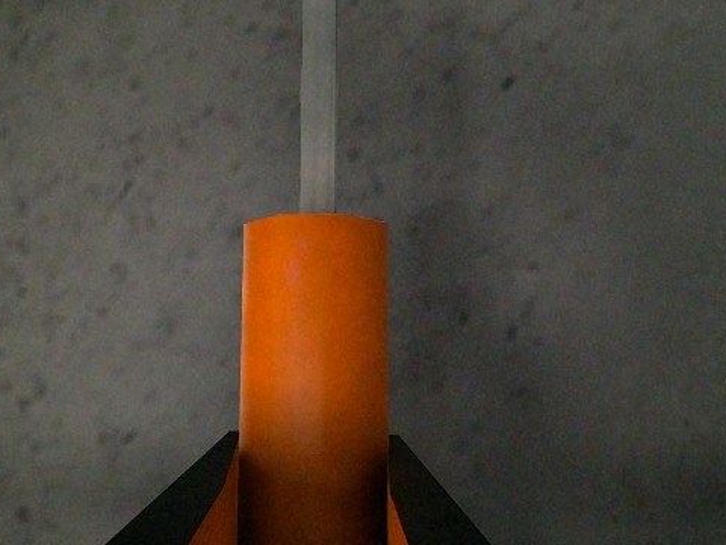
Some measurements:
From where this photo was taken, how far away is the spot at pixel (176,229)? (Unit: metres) 0.160 m
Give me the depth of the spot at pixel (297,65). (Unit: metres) 0.165 m
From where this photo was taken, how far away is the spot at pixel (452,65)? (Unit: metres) 0.164 m
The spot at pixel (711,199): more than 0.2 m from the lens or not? no
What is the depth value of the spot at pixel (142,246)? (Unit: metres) 0.159 m
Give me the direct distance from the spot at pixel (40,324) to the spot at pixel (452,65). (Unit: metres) 0.108 m
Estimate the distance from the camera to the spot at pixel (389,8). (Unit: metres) 0.166 m
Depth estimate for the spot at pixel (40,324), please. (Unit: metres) 0.157 m
